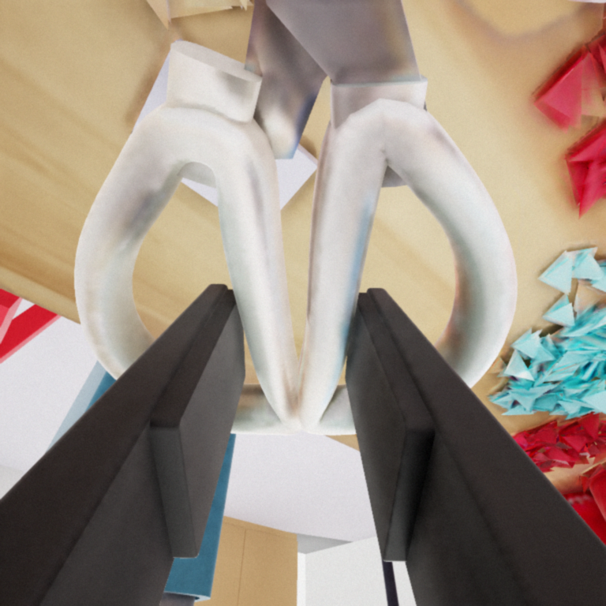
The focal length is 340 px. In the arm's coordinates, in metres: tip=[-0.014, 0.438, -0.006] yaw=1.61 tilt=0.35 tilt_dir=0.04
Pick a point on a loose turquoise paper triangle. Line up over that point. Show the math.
Loose turquoise paper triangle: pixel (566, 316)
Where the gripper would land: (300, 179)
Error right in the image ≈ 0.156 m
Error up in the image ≈ -0.077 m
Image right, in the arm's axes = (cos(yaw), sin(yaw)) = (cos(1.61), sin(1.61)) = (-0.039, 0.999)
Image up, in the arm's axes = (-sin(yaw), cos(yaw)) = (-0.999, -0.039)
Move = error right × image right + error up × image up = 0.156 × (-0.039, 0.999) + (-0.077) × (-0.999, -0.039) = (0.071, 0.159) m
Target = tip + move = (-0.014, 0.438) + (0.071, 0.159) = (0.057, 0.597) m
Distance to move = √(0.071² + 0.159²) = 0.174 m
Lined up already (within 0.02 m)? 0.174 ≥ 0.02, so no
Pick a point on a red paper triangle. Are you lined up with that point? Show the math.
Red paper triangle: pixel (566, 91)
Where the gripper would land: (300, 179)
Error right in the image ≈ 0.095 m
Error up in the image ≈ 0.033 m
Image right, in the arm's axes = (cos(yaw), sin(yaw)) = (cos(1.61), sin(1.61)) = (-0.039, 0.999)
Image up, in the arm's axes = (-sin(yaw), cos(yaw)) = (-0.999, -0.039)
Move = error right × image right + error up × image up = 0.095 × (-0.039, 0.999) + 0.033 × (-0.999, -0.039) = (-0.037, 0.094) m
Target = tip + move = (-0.014, 0.438) + (-0.037, 0.094) = (-0.051, 0.532) m
Distance to move = √((-0.037)² + 0.094²) = 0.101 m
Lined up (within 0.02 m)? 0.101 ≥ 0.02, so no
